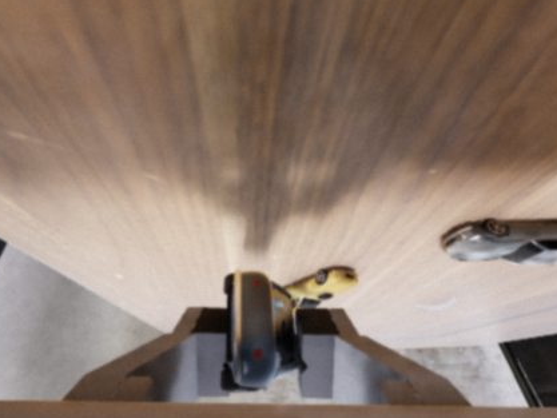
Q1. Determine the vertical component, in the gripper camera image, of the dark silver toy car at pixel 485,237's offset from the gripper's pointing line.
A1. 2.1 cm up

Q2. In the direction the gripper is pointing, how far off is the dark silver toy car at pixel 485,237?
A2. 4.2 cm

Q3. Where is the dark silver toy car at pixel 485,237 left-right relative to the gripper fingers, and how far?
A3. 10.2 cm right

